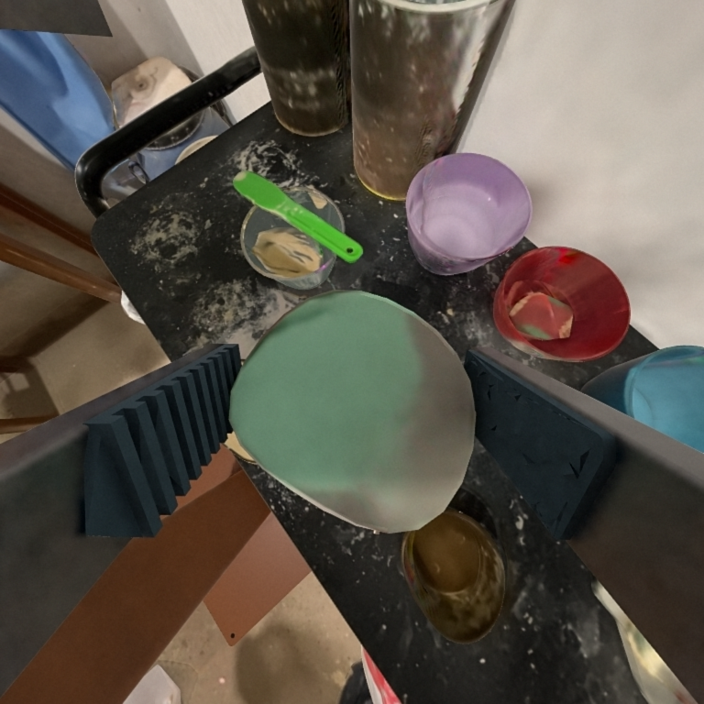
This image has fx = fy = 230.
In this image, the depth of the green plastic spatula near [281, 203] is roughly 0.216 m.
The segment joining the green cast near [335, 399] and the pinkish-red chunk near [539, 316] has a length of 0.238 m.
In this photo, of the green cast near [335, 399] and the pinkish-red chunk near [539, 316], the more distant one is the pinkish-red chunk.
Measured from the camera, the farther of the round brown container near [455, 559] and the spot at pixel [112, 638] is the spot at pixel [112, 638].
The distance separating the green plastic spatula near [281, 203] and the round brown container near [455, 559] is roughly 0.361 m.
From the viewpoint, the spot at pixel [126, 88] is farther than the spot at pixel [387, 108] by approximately 0.480 m.
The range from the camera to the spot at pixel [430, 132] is 0.209 m.
